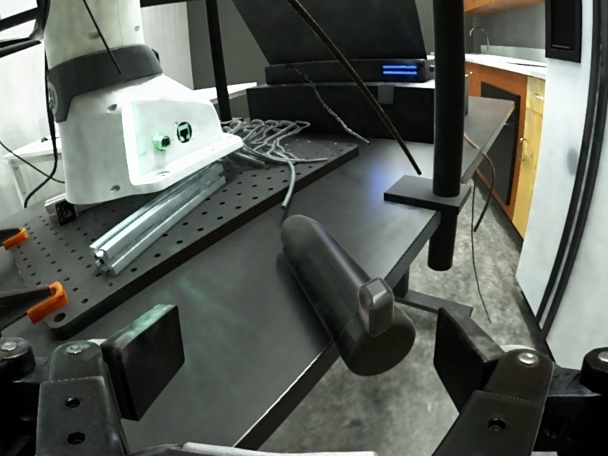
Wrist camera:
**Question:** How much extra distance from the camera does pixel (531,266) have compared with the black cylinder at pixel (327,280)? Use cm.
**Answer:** Seen from the camera, pixel (531,266) lies further off than the black cylinder at pixel (327,280) by about 89.9 cm.

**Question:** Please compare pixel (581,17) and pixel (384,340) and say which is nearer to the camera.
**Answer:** Depth-wise, of pixel (581,17) and pixel (384,340), the nearer is pixel (384,340).

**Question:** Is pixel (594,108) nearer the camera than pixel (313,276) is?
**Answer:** no

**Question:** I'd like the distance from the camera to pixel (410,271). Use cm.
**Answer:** From the lens, pixel (410,271) is about 156.0 cm away.

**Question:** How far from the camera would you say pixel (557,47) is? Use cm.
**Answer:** In this image, the depth of pixel (557,47) is roughly 75.3 cm.

